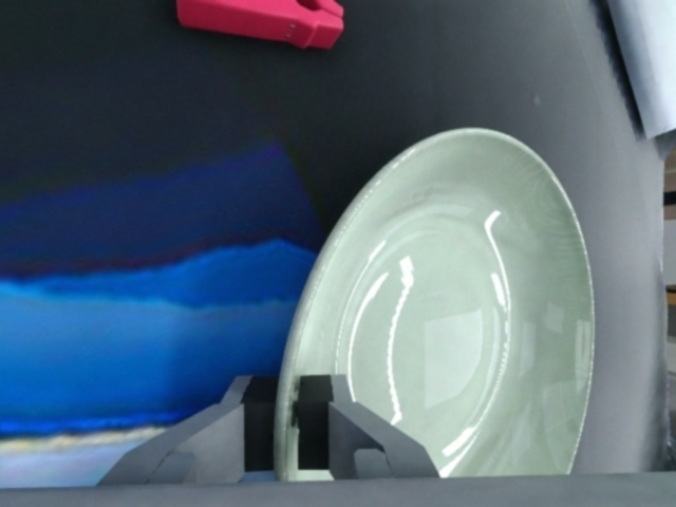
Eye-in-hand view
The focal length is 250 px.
- Tell me which of pixel 254,287 and pixel 428,343 sits nearer to the lens.
= pixel 254,287
- whats closer to the camera pixel 606,450 or pixel 549,434
= pixel 549,434
- how much deeper in the frame is pixel 641,443 than pixel 505,330
[cm] Digits only.
= 15.6
- what is distance between pixel 254,287 and pixel 428,343
[cm] Digits only.
= 9.4
- Range to pixel 606,14, in cm? Digits only.
= 25.7
- How far does pixel 641,443 sit from pixel 505,330, in cm? Digits only.
= 34.0
- Estimate the distance that separates pixel 549,434 and pixel 606,14. [cm] Digits only.
= 36.6
